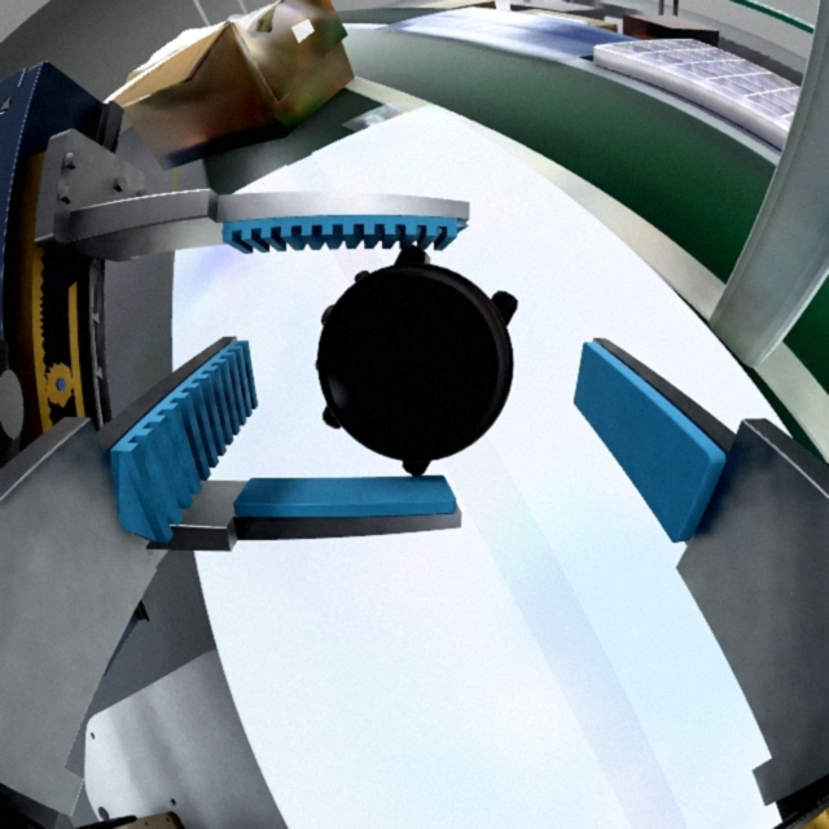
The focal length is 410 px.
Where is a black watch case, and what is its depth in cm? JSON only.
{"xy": [385, 367], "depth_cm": 8.7}
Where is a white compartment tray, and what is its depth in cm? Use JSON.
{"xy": [672, 68], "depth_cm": 32.1}
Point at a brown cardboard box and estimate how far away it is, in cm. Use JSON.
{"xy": [276, 79], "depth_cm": 37.8}
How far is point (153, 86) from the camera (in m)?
0.297
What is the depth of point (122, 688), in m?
0.769
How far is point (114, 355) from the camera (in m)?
1.386
